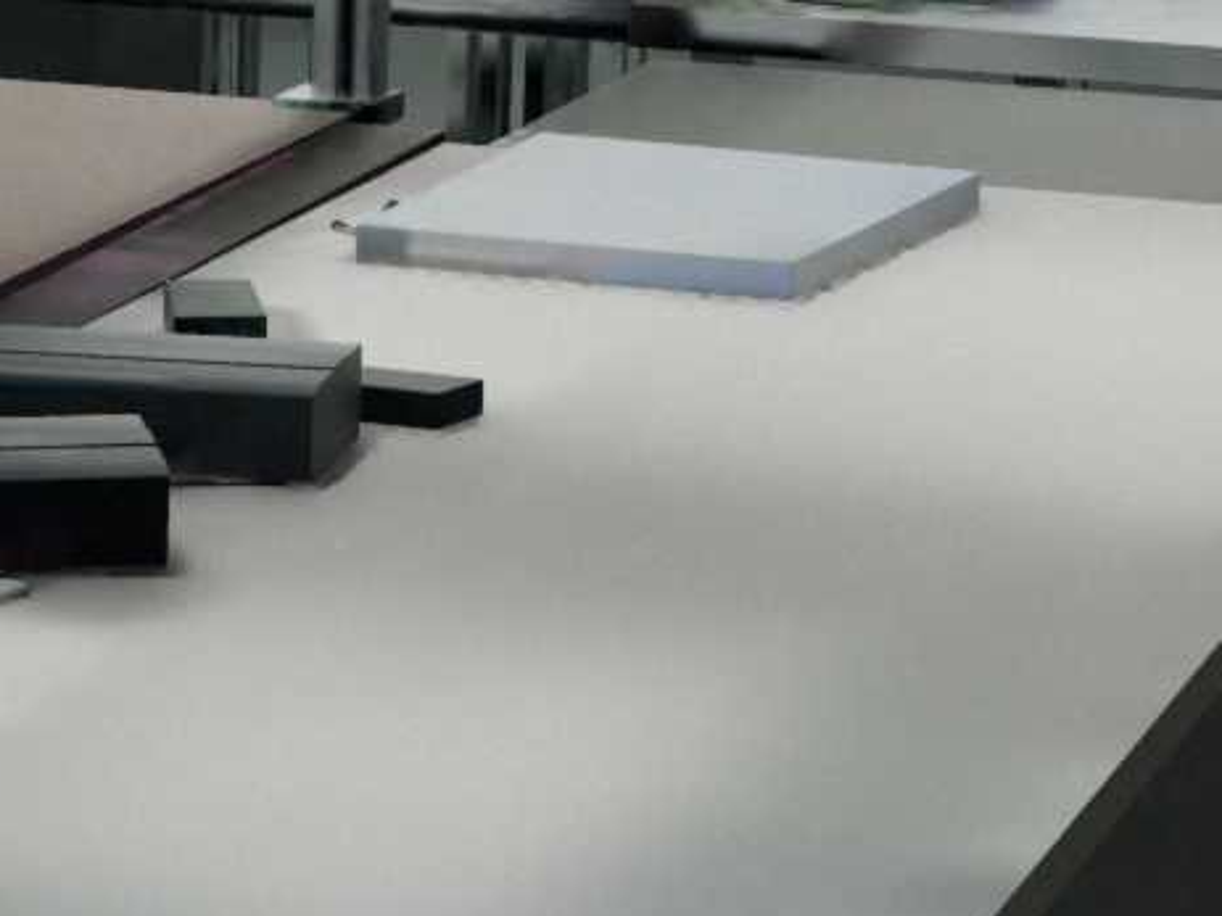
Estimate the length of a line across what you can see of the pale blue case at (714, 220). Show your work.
Actual span ≈ 29.1 cm
Opposite edges: (419, 195), (915, 238)
Span in pixels = √((915 − 419)² + (238 − 195)²) = 498 px
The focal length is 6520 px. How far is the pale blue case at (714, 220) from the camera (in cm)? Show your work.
Depth = focal length × actual span / span in pixels = 6520 × 29.1 / 498 = 381.0 cm
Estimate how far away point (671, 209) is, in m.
3.79
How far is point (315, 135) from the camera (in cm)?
410.9
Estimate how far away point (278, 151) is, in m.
4.04
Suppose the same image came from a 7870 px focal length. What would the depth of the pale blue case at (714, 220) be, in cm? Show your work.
Depth = focal length × actual span / span in pixels = 7870 × 29.1 / 498 = 459.9 cm
